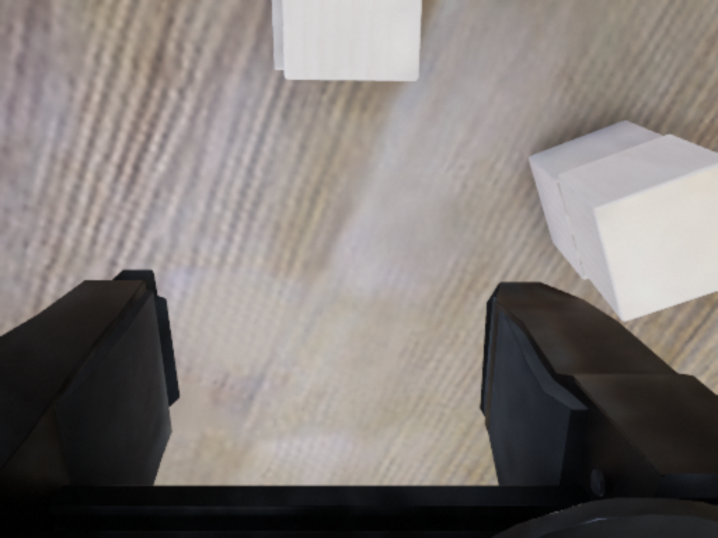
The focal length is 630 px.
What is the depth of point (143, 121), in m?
0.186
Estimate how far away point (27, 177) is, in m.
0.193
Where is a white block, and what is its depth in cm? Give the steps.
Position in the image: (641, 271)
Opposite edges: (629, 148), (680, 302)
Apparent size = √((680 - 629)² + (302 - 148)²) = 162 px
Actual size ≈ 3.9 cm
Depth = focal length · actual size / apparent size = 630 · 3.9 / 162 = 15.2 cm
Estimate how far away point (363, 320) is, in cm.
21.0
